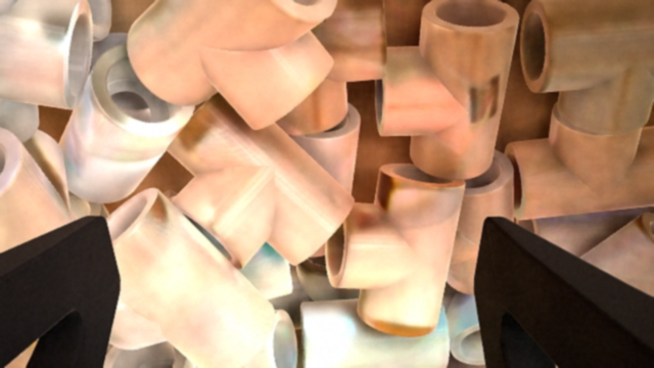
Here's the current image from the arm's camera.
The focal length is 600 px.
**Question:** Along the tool's pointing axis, how far past the tip is point (340,99)? (in mm)
**Answer:** about 129 millimetres

**Question:** What distance separates point (328,292) from the camera? (in mm)
**Answer:** about 273 millimetres

**Question:** How far ahead along the tool axis is point (555,239) from the TCP? (in mm)
**Answer:** about 134 millimetres

**Question:** Determine whether the gripper is lined up with point (340,99) to a tolerance of 17 millimetres. Answer yes or no.
**Answer:** no

